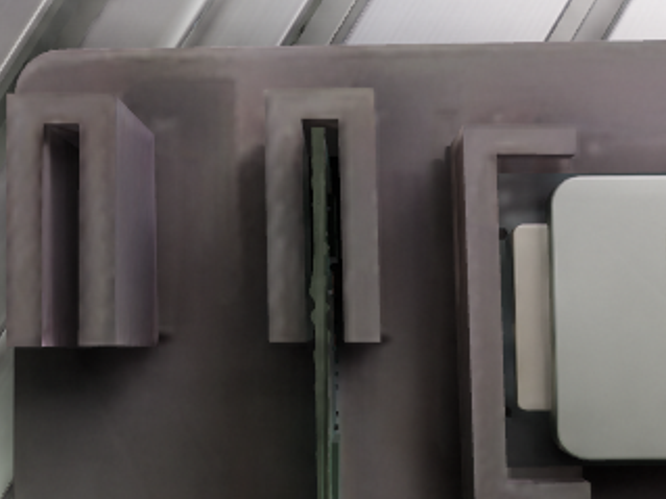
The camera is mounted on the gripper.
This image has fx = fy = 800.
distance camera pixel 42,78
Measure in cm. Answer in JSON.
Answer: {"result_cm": 13.8}
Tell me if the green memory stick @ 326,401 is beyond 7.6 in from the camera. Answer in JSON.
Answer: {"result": false}
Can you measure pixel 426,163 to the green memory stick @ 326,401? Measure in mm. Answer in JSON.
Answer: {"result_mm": 50}
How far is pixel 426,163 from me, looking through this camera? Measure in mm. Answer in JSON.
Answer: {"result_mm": 135}
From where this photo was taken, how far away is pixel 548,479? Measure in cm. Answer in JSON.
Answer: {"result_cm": 12.0}
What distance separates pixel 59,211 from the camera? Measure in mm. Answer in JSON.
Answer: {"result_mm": 118}
